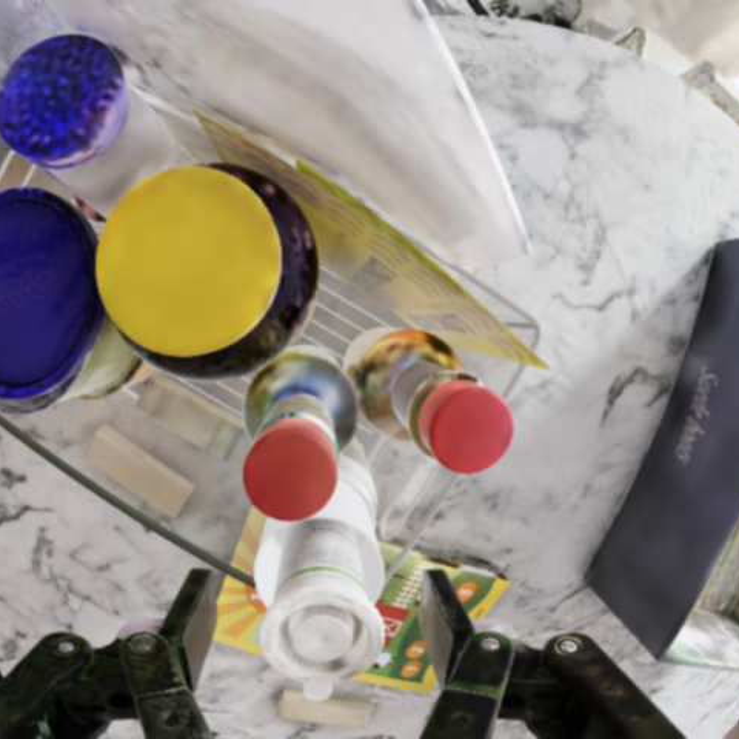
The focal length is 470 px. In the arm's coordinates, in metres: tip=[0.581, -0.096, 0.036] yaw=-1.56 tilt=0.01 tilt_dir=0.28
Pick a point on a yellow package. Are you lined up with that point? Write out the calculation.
Yellow package: at (356, 248)
Where the gripper would land: (316, 522)
Gap right in the picture: about 0.015 m
Gap up in the picture: about 0.115 m
Picture right, in the arm's axes = (cos(yaw), sin(yaw)) = (cos(-1.56), sin(-1.56)) = (0.011, -1.000)
Picture up, in the arm's axes = (-sin(yaw), cos(yaw)) = (1.000, 0.011)
Move = gap right * picture right + gap up * picture up = 0.015 * (0.011, -1.000) + 0.115 * (1.000, 0.011) = (0.115, -0.014) m
Target = tip + move = (0.581, -0.096) + (0.115, -0.014) = (0.696, -0.110) m
Distance to move = sqrt(0.115^2 + (-0.014)^2) = 0.116 m
Lined up (within 0.02 m)? 0.116 >= 0.02, so no
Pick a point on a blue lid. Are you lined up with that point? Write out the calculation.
Blue lid: at (17, 260)
Where the gripper would land: (316, 522)
Gap right in the picture: about -0.121 m
Gap up in the picture: about 0.113 m
Picture right, in the arm's axes = (cos(yaw), sin(yaw)) = (cos(-1.56), sin(-1.56)) = (0.011, -1.000)
Picture up, in the arm's axes = (-sin(yaw), cos(yaw)) = (1.000, 0.011)
Move = gap right * picture right + gap up * picture up = -0.121 * (0.011, -1.000) + 0.113 * (1.000, 0.011) = (0.112, 0.122) m
Target = tip + move = (0.581, -0.096) + (0.112, 0.122) = (0.693, 0.026) m
Distance to move = sqrt(0.112^2 + 0.122^2) = 0.166 m
Lined up (within 0.02 m)? 0.166 >= 0.02, so no
